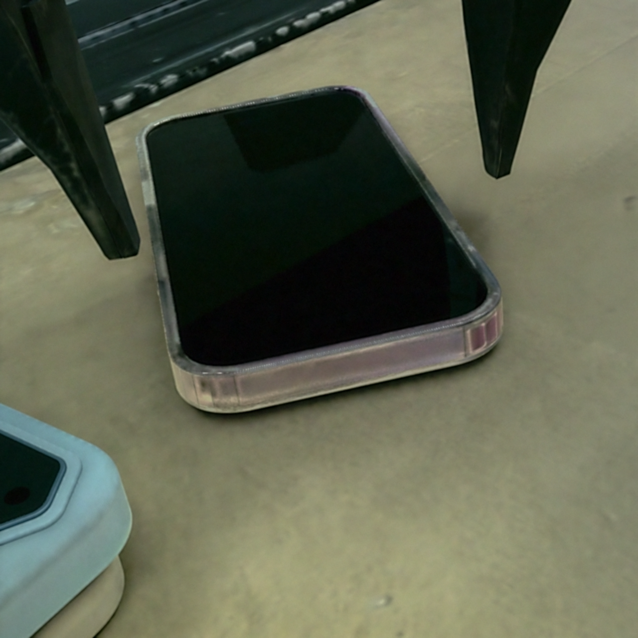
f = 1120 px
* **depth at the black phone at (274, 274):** 26.6 centimeters.
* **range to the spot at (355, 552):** 20.4 centimeters.
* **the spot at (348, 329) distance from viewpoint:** 24.3 centimeters.
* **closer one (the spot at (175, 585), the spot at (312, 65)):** The spot at (175, 585).
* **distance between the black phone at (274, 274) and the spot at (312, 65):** 16.7 centimeters.
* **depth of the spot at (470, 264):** 25.9 centimeters.
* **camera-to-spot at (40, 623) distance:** 17.7 centimeters.
